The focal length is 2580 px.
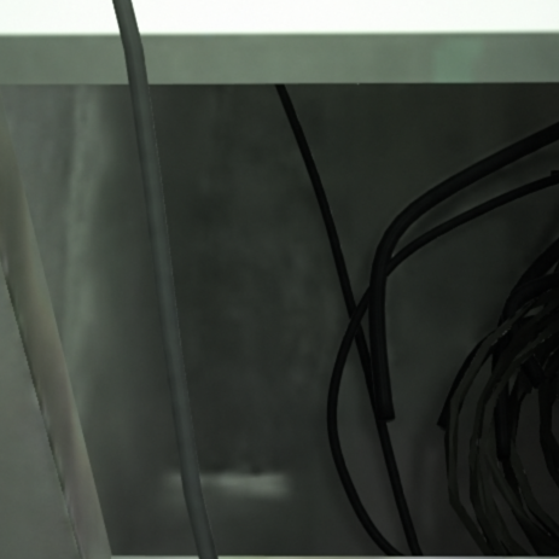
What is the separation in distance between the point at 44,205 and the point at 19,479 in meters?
0.53

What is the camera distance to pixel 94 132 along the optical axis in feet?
4.97

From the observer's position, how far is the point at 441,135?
150.6 cm

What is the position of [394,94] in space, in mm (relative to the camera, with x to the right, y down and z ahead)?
(68, -109, 1520)

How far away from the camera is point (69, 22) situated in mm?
668

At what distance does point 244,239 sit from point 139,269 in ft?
0.21

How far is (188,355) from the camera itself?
144.5 cm

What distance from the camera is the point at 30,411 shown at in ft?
3.04

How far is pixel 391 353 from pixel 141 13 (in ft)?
2.58

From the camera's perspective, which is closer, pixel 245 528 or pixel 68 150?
pixel 245 528

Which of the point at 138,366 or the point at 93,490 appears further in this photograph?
the point at 138,366

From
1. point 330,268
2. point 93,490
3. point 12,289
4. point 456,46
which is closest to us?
point 456,46

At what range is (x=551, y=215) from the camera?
4.853 feet

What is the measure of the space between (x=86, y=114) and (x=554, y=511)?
367 millimetres

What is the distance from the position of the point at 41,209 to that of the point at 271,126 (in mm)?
143

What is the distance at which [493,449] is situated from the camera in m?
1.39

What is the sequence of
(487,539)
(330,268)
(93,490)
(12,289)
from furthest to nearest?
(330,268)
(487,539)
(93,490)
(12,289)

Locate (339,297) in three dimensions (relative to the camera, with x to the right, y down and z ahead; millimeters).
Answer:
(34, 10, 1459)

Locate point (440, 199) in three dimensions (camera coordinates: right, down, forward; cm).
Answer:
(9.2, -4.6, 147.4)

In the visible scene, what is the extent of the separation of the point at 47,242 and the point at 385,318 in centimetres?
20.1

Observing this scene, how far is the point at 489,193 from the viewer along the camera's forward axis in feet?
4.88

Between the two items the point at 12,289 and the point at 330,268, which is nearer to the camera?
the point at 12,289

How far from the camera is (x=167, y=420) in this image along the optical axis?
4.682ft
